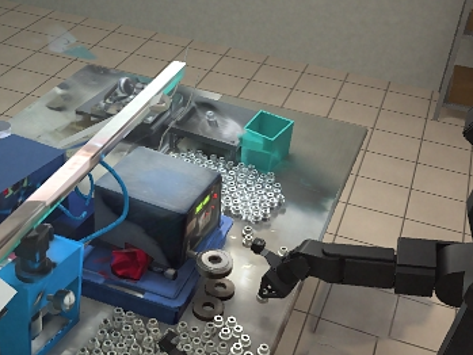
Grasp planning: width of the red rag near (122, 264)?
0.09 meters
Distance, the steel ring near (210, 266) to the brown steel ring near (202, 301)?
0.10 meters
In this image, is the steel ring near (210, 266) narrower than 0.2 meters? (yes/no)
yes
